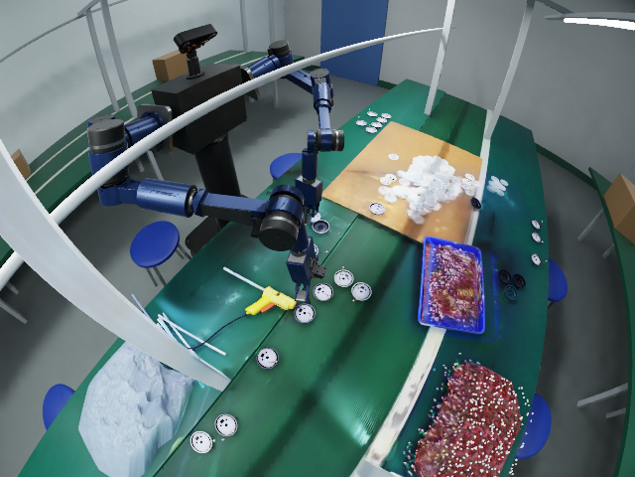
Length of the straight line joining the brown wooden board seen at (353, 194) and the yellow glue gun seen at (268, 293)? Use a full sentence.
The real-world distance between the brown wooden board seen at (353, 194) and the yellow glue gun seen at (268, 293) is approximately 56.6 centimeters.

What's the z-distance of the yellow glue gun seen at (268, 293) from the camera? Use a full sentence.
The camera sees the yellow glue gun seen at (268, 293) at a depth of 83.0 centimeters.

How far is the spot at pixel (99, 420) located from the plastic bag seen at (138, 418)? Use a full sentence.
distance from the spot at pixel (99, 420) to the plastic bag seen at (138, 418) is roughly 14.8 centimeters

